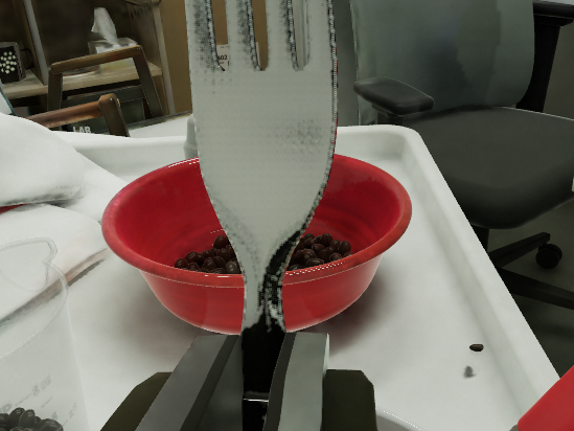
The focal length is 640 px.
Q1. From the camera, how far is the fork located at [274, 110]?
A1. Depth: 99 millimetres.

Q2. Depth estimate for the spot at [64, 69], please.
A2. The depth is 1656 millimetres.

Q3. The spot at [206, 176] — depth?
A3. Approximately 102 millimetres.

